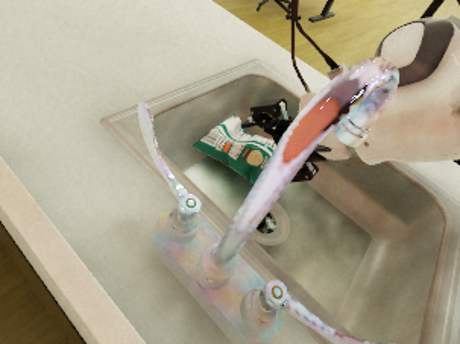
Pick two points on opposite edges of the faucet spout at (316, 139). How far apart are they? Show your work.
Physical size ≈ 15.1 cm
Endpoints: (224, 232), (393, 63)
Size in the image = √((393 − 224)² + (232 − 63)²) = 239 px
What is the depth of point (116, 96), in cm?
41.9
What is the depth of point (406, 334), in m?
0.332
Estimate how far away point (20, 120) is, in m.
0.344
